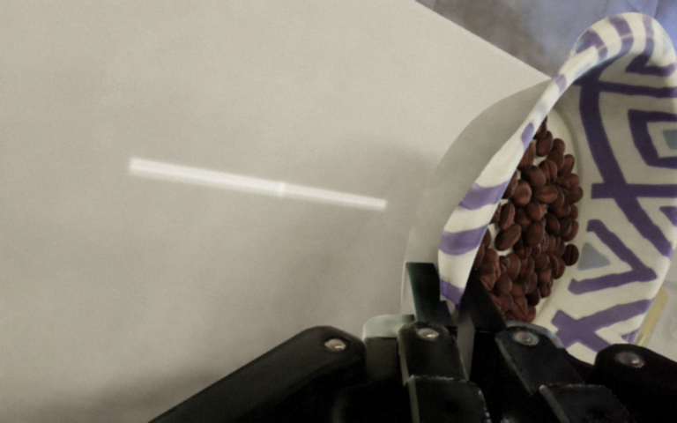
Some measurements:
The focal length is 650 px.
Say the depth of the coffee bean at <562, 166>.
Approximately 23.7 cm
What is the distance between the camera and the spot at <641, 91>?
Approximately 21.1 cm
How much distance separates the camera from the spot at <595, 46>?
Approximately 16.4 cm
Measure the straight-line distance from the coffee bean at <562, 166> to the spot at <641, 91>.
Approximately 3.8 cm
